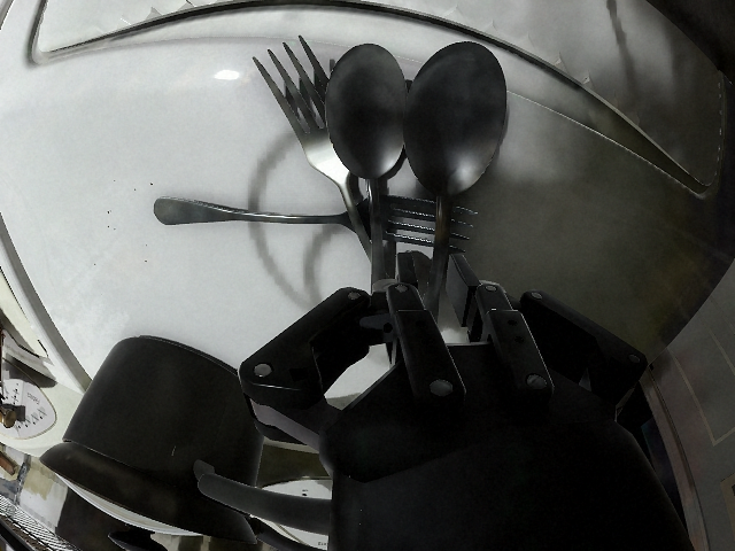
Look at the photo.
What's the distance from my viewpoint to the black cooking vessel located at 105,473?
13.1 cm.
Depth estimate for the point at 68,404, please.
32.5 cm.
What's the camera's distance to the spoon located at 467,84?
10.9 cm.
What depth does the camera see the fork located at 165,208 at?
15.7 cm.
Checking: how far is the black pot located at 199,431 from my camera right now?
19.9 cm.
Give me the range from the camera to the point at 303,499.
12.3 cm.
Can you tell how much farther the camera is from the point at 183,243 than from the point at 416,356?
9.4 cm.
